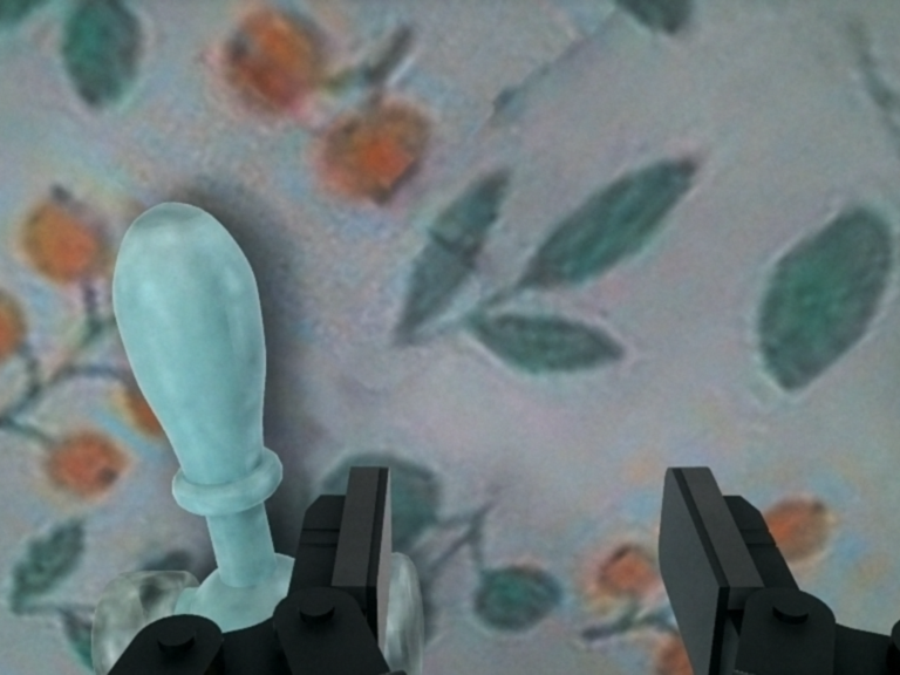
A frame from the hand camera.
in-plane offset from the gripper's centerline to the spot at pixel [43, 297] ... 11 cm to the left and 1 cm up
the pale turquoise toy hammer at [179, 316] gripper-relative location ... 7 cm to the left, 2 cm up and 5 cm forward
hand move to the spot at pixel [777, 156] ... 6 cm to the right, 4 cm up and 8 cm forward
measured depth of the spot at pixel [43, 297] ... 26 cm
